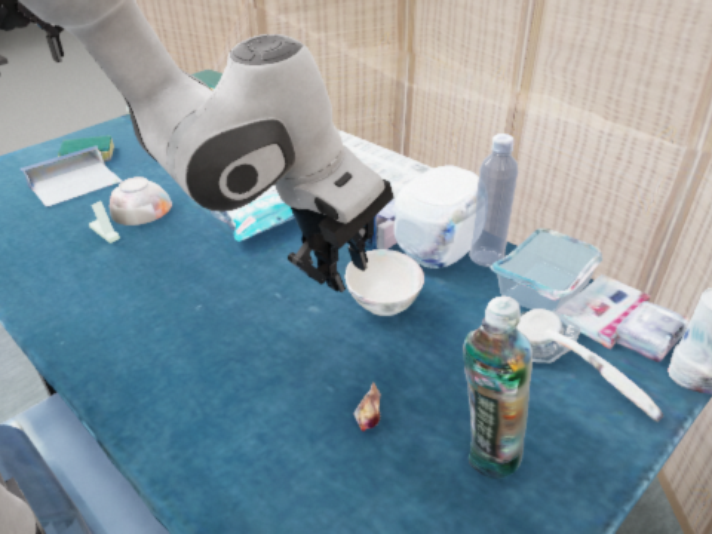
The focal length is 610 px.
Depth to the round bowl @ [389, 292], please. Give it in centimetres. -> 94.5 centimeters.
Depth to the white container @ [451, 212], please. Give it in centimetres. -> 93.2 centimeters.
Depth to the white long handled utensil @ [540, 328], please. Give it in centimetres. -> 83.5 centimeters.
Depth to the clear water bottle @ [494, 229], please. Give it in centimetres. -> 95.8 centimeters.
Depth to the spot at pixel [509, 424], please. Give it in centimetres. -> 63.8 centimeters.
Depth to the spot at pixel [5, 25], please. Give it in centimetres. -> 86.3 centimeters.
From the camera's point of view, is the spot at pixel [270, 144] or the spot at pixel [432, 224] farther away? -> The spot at pixel [432, 224].
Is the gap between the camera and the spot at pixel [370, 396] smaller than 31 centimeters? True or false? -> False.
